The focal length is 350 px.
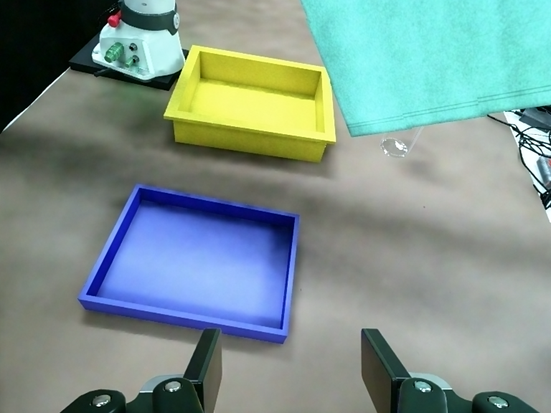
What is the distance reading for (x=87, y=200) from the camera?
0.64m

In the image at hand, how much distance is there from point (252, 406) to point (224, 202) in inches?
12.96

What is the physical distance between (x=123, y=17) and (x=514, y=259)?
99.0cm

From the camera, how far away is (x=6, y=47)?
0.67m

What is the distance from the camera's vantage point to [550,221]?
0.80 meters

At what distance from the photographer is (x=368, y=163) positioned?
81.7 cm

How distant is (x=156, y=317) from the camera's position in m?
0.51

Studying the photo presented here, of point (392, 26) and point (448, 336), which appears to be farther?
point (448, 336)

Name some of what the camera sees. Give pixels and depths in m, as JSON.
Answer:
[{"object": "tub", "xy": [283, 110], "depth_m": 0.887}, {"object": "blue container", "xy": [228, 256], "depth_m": 0.608}]

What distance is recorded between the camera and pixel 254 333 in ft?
1.67

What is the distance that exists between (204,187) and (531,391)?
25.76 inches

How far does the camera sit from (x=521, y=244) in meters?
0.73

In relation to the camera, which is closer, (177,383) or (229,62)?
(177,383)

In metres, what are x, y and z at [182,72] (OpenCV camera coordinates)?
(-0.213, -0.308, 0.796)

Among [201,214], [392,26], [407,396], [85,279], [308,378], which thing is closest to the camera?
[407,396]

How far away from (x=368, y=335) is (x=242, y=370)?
42.0 centimetres

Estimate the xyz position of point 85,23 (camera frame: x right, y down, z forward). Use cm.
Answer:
(-48.6, -46.8, 88.8)

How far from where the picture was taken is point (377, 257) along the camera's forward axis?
65.8 centimetres
